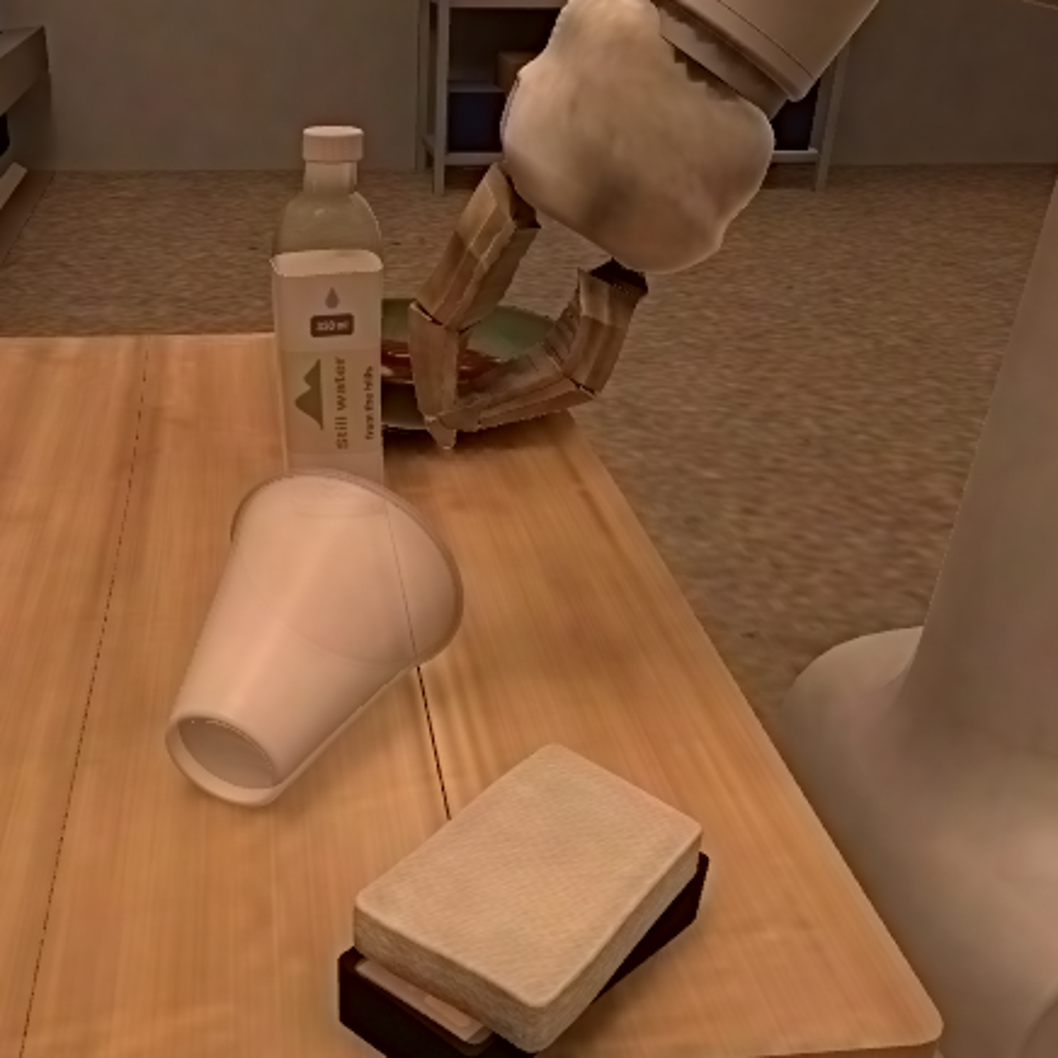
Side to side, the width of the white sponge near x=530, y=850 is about 7 cm.
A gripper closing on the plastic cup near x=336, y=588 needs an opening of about 9 cm.
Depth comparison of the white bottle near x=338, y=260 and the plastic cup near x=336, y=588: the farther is the white bottle.
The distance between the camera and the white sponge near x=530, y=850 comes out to 42 cm.
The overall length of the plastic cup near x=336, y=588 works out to 14 cm.
